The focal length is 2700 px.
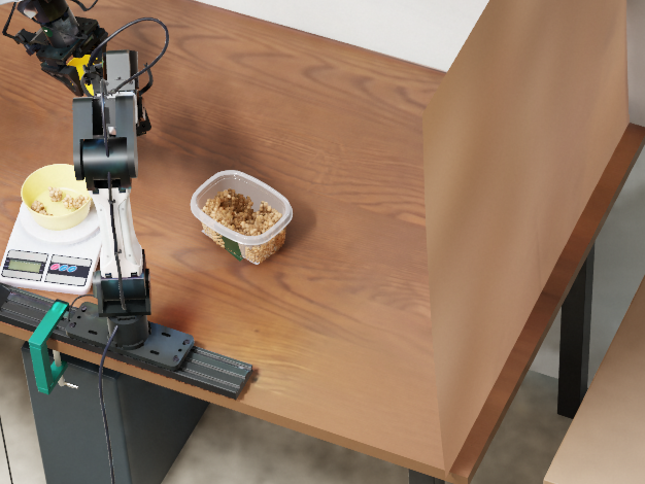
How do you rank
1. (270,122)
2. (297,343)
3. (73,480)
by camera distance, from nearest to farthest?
1. (297,343)
2. (270,122)
3. (73,480)

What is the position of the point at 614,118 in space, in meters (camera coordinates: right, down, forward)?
(0.487, -0.205, 4.505)

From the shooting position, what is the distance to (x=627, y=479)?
4085 millimetres

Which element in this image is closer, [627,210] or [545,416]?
[627,210]

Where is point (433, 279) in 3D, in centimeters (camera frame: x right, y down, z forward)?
(15.6, 5.3, 379.8)

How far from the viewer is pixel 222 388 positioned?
4209mm

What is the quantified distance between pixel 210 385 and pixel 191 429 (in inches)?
35.52

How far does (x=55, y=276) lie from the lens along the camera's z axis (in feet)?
14.385

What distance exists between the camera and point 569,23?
13.489 feet

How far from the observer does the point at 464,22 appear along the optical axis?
4.591 m

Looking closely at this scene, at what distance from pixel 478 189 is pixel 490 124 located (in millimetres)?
100

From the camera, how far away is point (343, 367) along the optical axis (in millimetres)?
4255

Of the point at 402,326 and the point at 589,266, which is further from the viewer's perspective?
the point at 589,266

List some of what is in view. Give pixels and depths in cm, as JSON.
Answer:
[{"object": "clear plastic container", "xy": [219, 183], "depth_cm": 445.0}]

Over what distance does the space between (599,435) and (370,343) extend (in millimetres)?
399

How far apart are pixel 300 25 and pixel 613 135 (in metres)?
0.617

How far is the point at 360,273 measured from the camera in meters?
4.386

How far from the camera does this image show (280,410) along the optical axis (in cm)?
420.1
